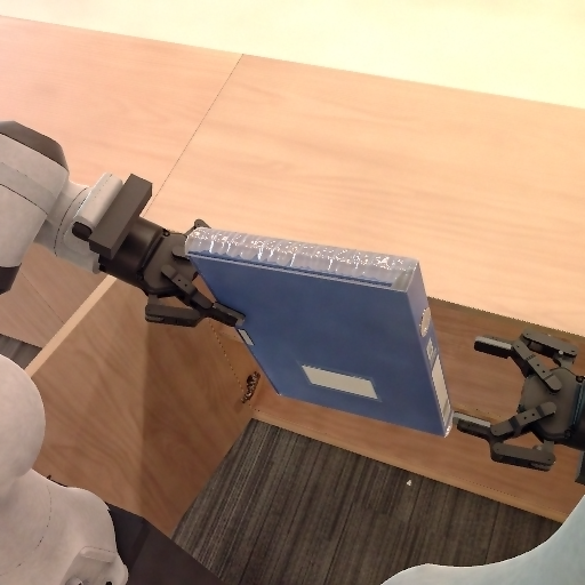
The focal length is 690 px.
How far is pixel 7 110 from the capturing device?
4.323 ft

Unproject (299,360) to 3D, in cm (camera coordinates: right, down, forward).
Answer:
(0.9, 8.1, 82.3)

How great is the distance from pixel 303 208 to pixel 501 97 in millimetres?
389

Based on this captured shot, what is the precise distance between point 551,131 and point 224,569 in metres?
1.232

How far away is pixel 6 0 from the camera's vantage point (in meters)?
1.784

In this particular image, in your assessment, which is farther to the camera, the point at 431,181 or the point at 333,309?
the point at 431,181

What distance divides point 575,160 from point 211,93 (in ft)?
2.083

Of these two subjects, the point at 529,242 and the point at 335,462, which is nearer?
the point at 529,242

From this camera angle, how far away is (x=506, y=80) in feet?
4.554

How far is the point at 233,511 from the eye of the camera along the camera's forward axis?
5.740ft

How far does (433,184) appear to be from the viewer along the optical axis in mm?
1080

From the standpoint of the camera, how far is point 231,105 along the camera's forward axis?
123.8 centimetres

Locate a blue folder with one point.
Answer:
(373, 304)

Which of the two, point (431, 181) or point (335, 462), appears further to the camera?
point (335, 462)

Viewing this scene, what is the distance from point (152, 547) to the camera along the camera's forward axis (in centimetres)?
86.7

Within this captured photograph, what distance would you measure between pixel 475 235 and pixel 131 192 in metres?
0.525

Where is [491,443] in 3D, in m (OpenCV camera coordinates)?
(0.200, 0.152, 0.697)

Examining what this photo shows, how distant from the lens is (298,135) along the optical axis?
1176 mm
